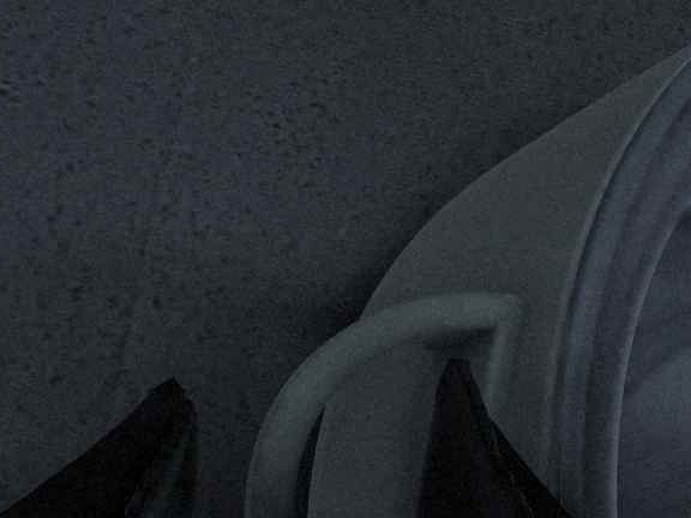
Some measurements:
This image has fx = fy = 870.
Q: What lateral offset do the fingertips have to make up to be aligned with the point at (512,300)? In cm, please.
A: 3.1 centimeters right
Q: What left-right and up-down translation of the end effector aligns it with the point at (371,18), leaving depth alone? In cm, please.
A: 1.2 centimeters right and 3.4 centimeters up
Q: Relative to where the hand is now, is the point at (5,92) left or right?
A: Left
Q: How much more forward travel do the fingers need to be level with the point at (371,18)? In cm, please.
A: Approximately 20.8 centimeters
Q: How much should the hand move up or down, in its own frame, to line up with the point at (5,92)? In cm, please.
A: 1.9 centimeters up
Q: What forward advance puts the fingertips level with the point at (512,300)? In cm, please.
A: Approximately 3.2 centimeters
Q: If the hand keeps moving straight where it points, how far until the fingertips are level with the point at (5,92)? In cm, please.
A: Approximately 15.0 centimeters
